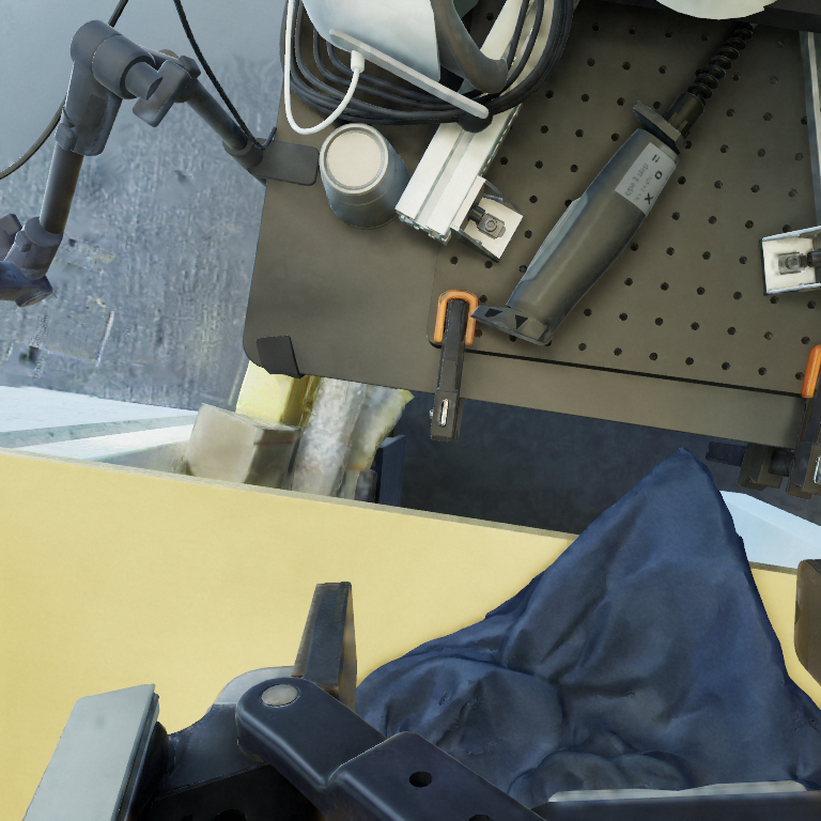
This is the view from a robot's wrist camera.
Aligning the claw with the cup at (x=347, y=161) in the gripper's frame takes 0.07 metres to the left and 0.11 metres up.
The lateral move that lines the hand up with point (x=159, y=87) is 0.15 metres to the left.
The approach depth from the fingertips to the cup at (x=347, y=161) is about 0.40 metres.
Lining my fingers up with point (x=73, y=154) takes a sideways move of 0.21 metres to the left.
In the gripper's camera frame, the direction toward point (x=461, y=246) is up.
